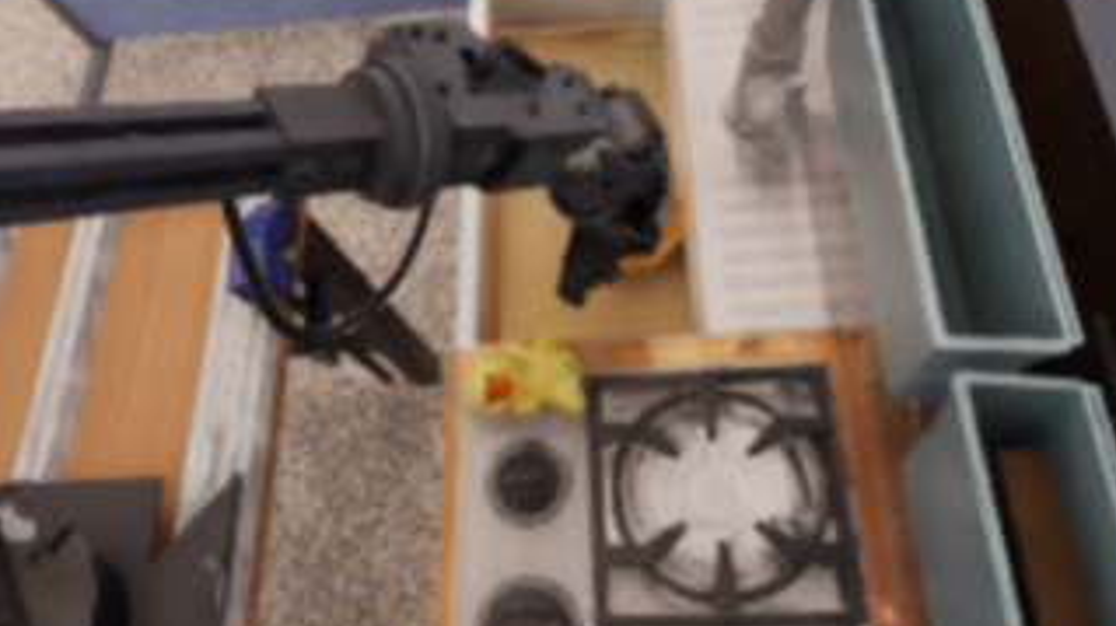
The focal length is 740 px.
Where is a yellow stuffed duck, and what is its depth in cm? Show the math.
Location: (554, 361)
Opposite edges: (465, 397), (577, 367)
Apparent size = sqrt((577 - 465)^2 + (397 - 367)^2) = 116 px
Real size ≈ 6.5 cm
Distance from the camera = focal length * real size / apparent size = 740 * 6.5 / 116 = 41.5 cm
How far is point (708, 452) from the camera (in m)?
0.412
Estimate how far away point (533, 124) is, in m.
0.251
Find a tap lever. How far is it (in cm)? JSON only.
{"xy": [781, 131], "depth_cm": 43.7}
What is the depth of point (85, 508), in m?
0.428
